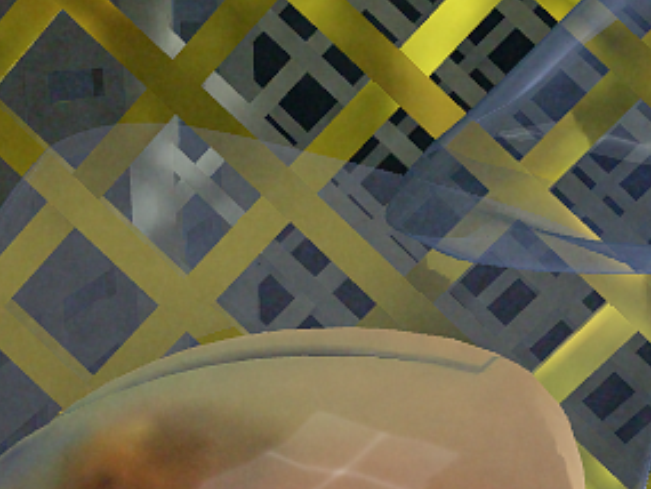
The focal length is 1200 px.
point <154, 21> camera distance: 0.290 meters
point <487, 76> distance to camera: 0.411 meters
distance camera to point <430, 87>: 0.152 meters
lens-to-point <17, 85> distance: 0.223 meters
